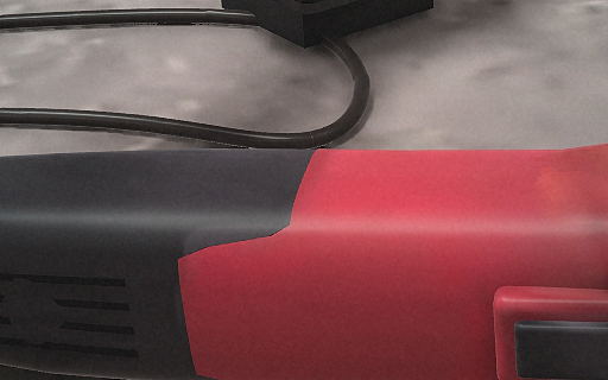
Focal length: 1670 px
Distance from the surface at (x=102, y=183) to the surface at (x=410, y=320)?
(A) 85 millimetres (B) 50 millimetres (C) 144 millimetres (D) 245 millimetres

(A) 85 millimetres

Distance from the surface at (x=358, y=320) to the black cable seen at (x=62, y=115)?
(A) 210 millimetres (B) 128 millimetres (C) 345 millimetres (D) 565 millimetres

(A) 210 millimetres

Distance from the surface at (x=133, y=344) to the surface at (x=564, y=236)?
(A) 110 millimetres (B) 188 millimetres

(A) 110 millimetres

